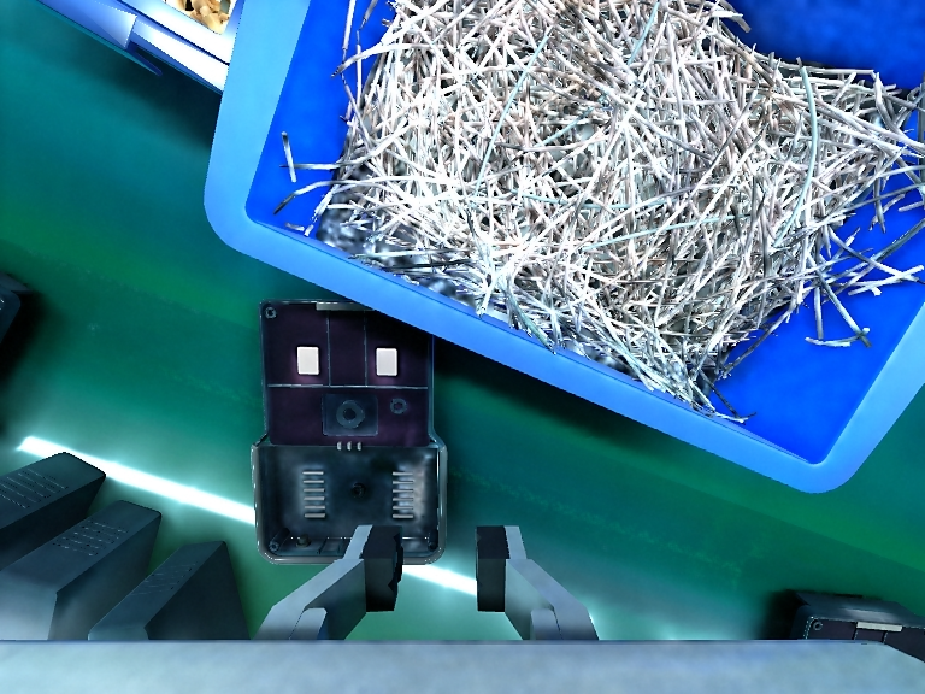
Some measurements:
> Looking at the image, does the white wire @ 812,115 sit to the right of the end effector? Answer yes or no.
yes
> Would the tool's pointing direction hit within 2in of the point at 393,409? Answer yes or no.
yes
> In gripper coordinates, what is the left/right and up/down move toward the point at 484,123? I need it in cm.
right 1.7cm, then up 15.2cm
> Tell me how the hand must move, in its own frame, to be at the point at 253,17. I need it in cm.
left 5.4cm, then up 16.6cm, then forward 0.7cm
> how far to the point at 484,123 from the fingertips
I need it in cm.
around 15.8cm
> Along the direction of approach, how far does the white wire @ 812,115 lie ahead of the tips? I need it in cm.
around 3.6cm
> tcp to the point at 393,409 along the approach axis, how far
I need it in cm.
around 5.6cm
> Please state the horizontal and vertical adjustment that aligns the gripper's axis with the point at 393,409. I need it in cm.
left 2.7cm, then up 2.8cm
